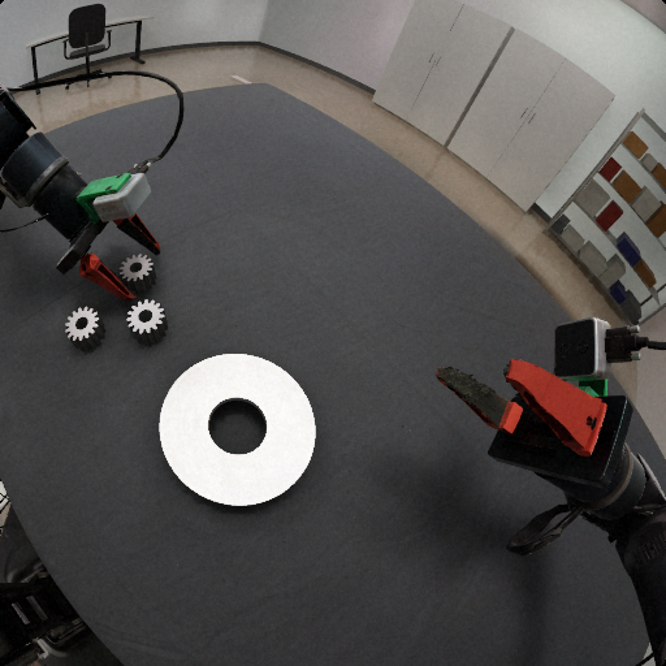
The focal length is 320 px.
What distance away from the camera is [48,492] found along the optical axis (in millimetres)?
192

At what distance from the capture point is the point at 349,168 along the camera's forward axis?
59.3 cm

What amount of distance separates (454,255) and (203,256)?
1.362 ft

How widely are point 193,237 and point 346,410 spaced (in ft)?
0.972

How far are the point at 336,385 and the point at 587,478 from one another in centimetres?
25.9

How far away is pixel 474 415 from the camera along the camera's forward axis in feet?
1.227

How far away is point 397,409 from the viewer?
1.146 feet

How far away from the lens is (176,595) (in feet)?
0.624

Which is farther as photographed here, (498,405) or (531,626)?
(531,626)

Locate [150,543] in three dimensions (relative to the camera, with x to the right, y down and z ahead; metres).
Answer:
(-0.160, 0.184, 0.208)

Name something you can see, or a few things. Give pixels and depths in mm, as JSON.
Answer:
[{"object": "silver gear", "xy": [138, 279], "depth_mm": 310}]

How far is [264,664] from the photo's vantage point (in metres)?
0.174

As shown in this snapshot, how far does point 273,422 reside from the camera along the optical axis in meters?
0.269

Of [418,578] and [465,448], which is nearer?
[418,578]

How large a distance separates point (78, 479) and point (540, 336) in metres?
0.692

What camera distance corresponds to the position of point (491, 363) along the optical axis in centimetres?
42.9

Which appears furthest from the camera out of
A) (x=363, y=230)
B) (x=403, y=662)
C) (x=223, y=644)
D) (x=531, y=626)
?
(x=363, y=230)

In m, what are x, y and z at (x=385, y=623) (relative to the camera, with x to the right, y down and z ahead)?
(0.051, 0.283, 0.220)
